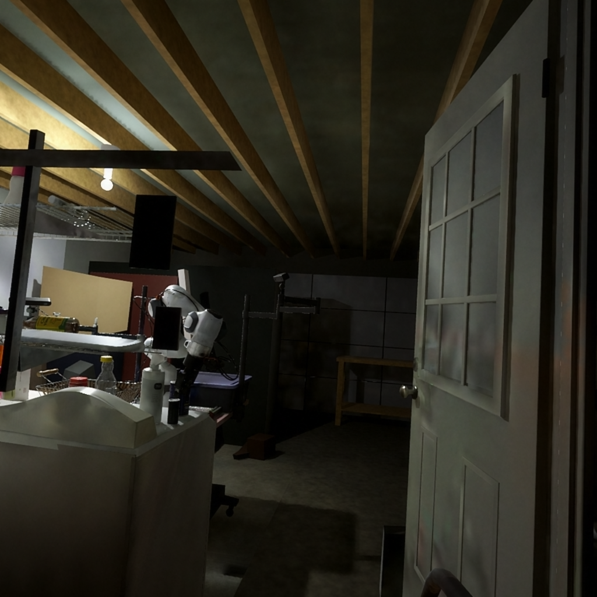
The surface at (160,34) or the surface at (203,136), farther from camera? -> The surface at (203,136).
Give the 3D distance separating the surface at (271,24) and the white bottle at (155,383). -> 1.51m.
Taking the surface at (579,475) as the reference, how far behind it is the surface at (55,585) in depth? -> 0.44m.
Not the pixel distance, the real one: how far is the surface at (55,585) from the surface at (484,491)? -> 1.32m.
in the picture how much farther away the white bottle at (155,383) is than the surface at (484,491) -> 0.39m.
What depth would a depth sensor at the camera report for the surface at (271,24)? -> 1.56m.
